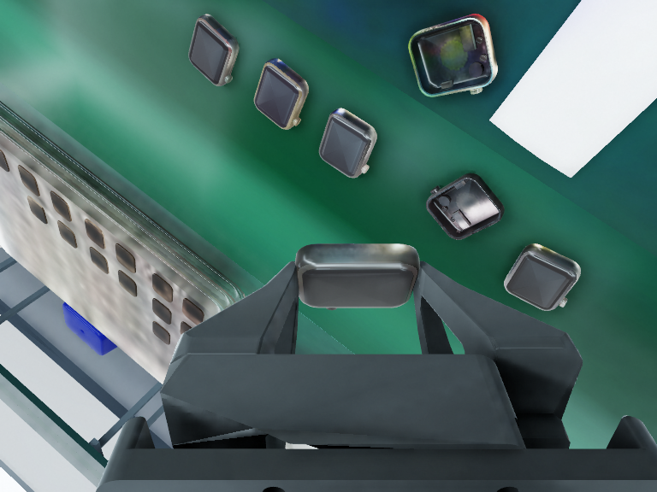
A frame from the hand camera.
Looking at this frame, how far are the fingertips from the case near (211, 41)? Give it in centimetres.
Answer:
25.1
